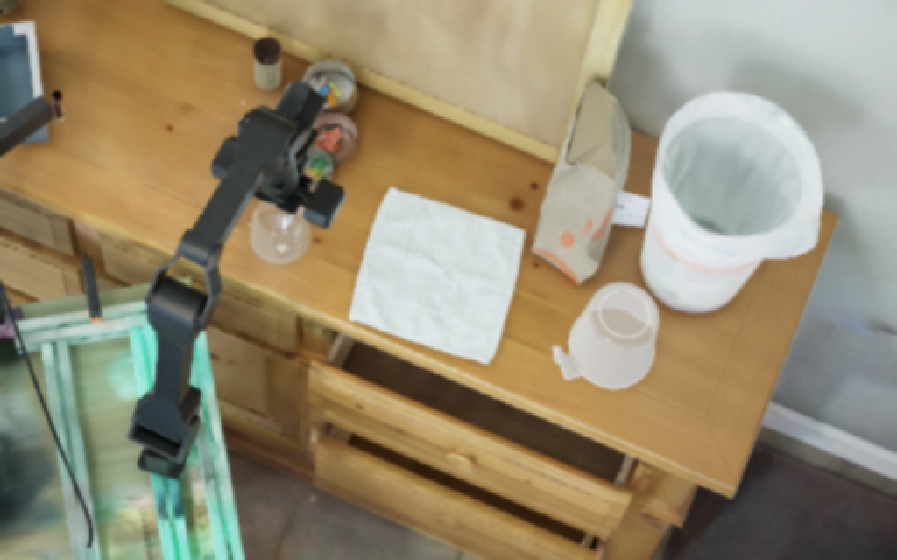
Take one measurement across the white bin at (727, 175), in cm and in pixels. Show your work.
Physical span ≈ 23.4 cm
Edge pixels: (651, 193), (819, 218)
Span in the image = √((819 - 651)² + (218 - 193)²) = 170 px
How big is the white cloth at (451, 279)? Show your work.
Physical span ≈ 23.1 cm
Edge pixels: (364, 251), (511, 299)
Span in the image = √((511 - 364)² + (299 - 251)²) = 155 px
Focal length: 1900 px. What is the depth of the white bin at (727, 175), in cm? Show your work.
Distance from the camera = focal length · physical span / span in the image = 1900 · 23.4 / 170 = 261.5 cm
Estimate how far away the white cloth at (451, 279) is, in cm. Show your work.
Distance from the camera = focal length · physical span / span in the image = 1900 · 23.1 / 155 = 283.2 cm
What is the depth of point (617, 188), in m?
2.724
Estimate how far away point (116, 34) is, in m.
2.977
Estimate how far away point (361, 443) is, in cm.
350.6
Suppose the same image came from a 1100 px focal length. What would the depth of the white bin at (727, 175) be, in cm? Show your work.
Distance from the camera = focal length · physical span / span in the image = 1100 · 23.4 / 170 = 151.4 cm
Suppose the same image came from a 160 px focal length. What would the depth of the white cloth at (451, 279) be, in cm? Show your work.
Distance from the camera = focal length · physical span / span in the image = 160 · 23.1 / 155 = 23.8 cm
